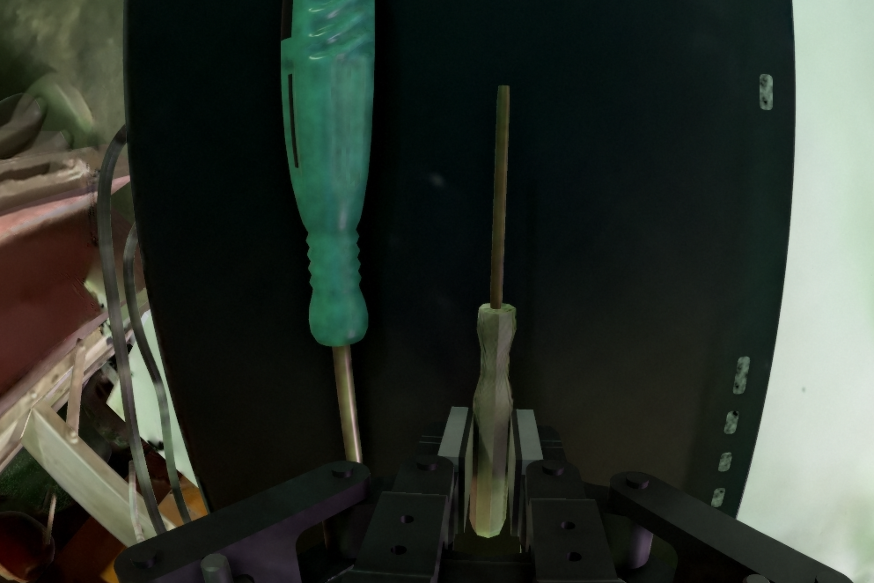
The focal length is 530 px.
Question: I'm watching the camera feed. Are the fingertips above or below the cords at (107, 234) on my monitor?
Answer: Below.

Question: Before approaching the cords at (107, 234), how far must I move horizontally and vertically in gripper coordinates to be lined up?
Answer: 181 millimetres left; 68 millimetres up.

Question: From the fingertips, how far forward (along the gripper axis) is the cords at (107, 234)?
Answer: ~62 millimetres.

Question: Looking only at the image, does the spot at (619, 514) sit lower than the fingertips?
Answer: Yes.

